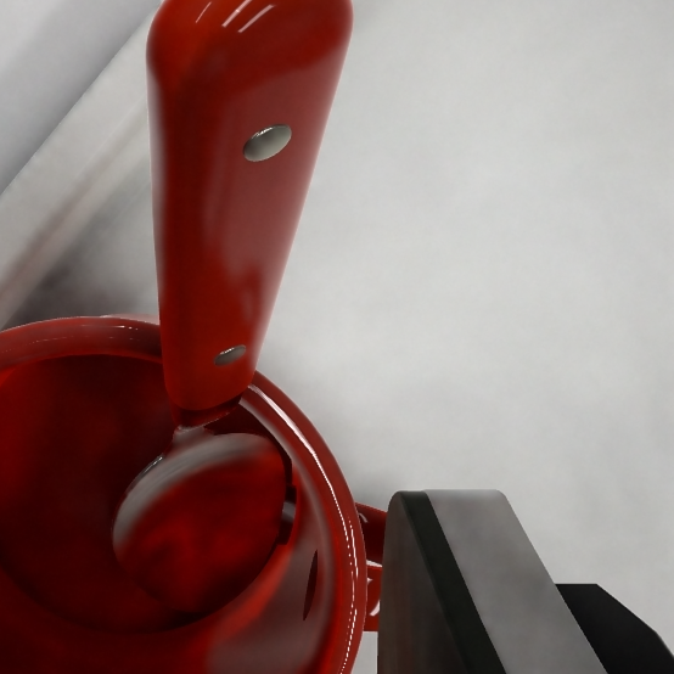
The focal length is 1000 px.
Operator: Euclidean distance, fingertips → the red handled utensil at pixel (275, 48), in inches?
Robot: Looks like 1.7 in.
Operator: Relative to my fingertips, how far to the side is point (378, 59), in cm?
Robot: Approximately 4.4 cm right.
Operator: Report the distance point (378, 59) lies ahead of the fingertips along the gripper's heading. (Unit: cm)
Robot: 18.2 cm in the pointing direction.
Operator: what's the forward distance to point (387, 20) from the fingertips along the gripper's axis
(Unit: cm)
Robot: 18.4 cm more.
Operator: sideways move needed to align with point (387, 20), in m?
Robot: I'd say 0.045 m right.
